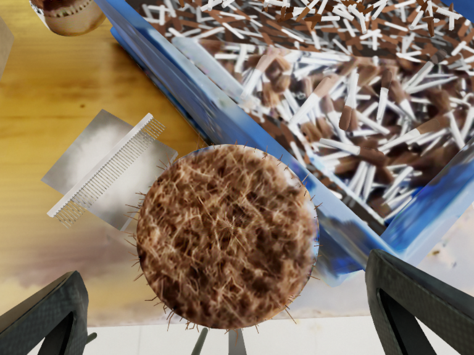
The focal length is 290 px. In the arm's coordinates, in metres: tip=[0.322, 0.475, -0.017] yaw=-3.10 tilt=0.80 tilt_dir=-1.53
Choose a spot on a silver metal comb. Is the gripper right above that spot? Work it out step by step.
Silver metal comb: at (98, 169)
Where the gripper would land: (227, 274)
Gap right in the image ≈ -0.133 m
Gap up in the image ≈ 0.115 m
Image right, in the arm's axes = (cos(yaw), sin(yaw)) = (cos(-3.10), sin(-3.10)) = (-0.999, -0.042)
Image up, in the arm's axes = (-sin(yaw), cos(yaw)) = (0.042, -0.999)
Move = gap right × image right + gap up × image up = -0.133 × (-0.999, -0.042) + 0.115 × (0.042, -0.999) = (0.138, -0.109) m
Goal = tip + move = (0.322, 0.475) + (0.138, -0.109) = (0.460, 0.366) m
Length of the move = √(0.138² + (-0.109)²) = 0.176 m
Lined up (within 0.02 m)? 0.176 ≥ 0.02, so no
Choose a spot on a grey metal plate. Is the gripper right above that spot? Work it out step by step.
Grey metal plate: at (124, 187)
Where the gripper would land: (227, 274)
Gap right in the image ≈ -0.106 m
Gap up in the image ≈ 0.094 m
Image right, in the arm's axes = (cos(yaw), sin(yaw)) = (cos(-3.10), sin(-3.10)) = (-0.999, -0.042)
Image up, in the arm's axes = (-sin(yaw), cos(yaw)) = (0.042, -0.999)
Move = gap right × image right + gap up × image up = -0.106 × (-0.999, -0.042) + 0.094 × (0.042, -0.999) = (0.110, -0.089) m
Goal = tip + move = (0.322, 0.475) + (0.110, -0.089) = (0.432, 0.386) m
Length of the move = √(0.110² + (-0.089)²) = 0.141 m
Lined up (within 0.02 m)? 0.141 ≥ 0.02, so no
